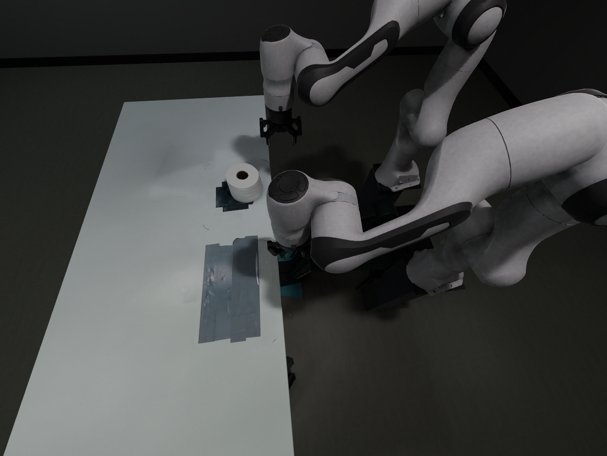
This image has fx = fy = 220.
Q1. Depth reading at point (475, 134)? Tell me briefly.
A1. Roughly 12 inches from the viewpoint.

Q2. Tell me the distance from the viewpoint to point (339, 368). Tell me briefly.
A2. Looks like 52 inches.

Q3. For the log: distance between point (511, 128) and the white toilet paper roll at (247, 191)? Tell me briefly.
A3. Straight line: 31 inches.

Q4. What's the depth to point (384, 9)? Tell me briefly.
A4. Maybe 19 inches.

